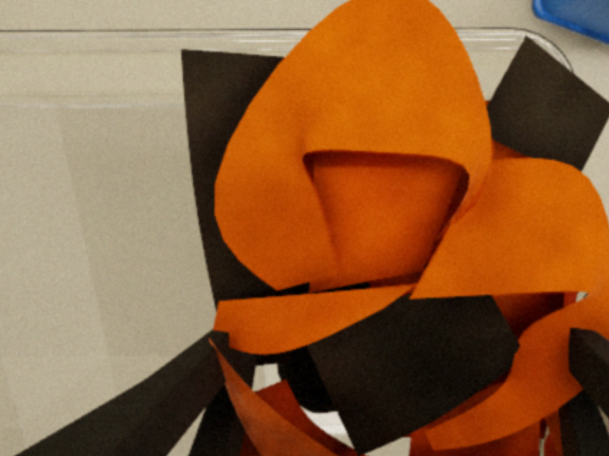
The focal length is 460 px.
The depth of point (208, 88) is ten centimetres.
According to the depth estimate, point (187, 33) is fourteen centimetres from the camera.
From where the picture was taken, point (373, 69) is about nine centimetres away.
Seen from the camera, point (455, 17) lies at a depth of nineteen centimetres.
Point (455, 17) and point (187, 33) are eleven centimetres apart.
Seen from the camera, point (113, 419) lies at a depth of seven centimetres.
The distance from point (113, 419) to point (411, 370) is six centimetres.
